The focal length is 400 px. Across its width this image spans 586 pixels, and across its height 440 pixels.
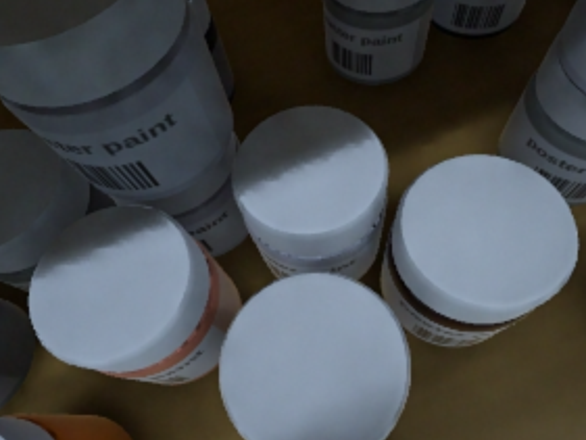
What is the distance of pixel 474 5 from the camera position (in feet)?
0.602

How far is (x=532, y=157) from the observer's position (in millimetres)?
143

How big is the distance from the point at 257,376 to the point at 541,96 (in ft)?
0.412

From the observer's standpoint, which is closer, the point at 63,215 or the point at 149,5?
the point at 149,5

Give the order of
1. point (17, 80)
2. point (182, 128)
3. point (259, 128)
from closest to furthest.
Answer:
point (17, 80)
point (182, 128)
point (259, 128)

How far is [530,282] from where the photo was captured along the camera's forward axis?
9.3 cm

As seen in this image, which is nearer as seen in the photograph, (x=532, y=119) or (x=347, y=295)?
(x=347, y=295)

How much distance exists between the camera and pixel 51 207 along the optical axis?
0.124m

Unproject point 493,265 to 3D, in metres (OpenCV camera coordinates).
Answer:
(0.050, 0.012, 0.096)

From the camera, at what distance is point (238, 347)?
0.314ft

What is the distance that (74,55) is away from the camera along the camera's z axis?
0.249 feet

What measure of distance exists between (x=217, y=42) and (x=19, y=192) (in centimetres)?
9.8

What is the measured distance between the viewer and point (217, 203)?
5.38 inches

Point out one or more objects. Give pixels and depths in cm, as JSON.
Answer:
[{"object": "paint jar", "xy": [570, 157], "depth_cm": 13.1}]

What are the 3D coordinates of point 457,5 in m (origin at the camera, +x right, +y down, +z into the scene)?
(0.076, -0.097, 0.187)

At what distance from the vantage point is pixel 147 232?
0.374ft
